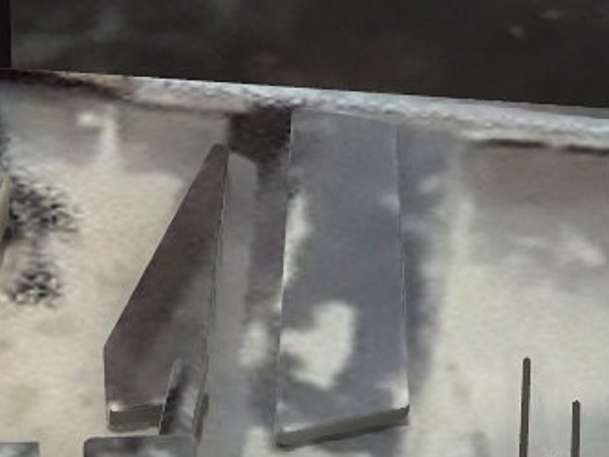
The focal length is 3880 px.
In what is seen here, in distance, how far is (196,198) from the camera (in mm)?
794

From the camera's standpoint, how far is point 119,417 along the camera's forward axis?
2.447ft

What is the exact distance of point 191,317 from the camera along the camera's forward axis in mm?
766

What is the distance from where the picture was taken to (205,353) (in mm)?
759

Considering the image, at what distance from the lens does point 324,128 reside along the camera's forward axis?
815 millimetres

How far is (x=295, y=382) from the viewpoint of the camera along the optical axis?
0.753 m

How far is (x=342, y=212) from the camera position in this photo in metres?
0.794

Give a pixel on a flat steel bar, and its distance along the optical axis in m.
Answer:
(346,328), 0.766 m

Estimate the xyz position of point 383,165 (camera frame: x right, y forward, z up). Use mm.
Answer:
(16, 806, 13)

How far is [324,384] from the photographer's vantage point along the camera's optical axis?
2.471ft
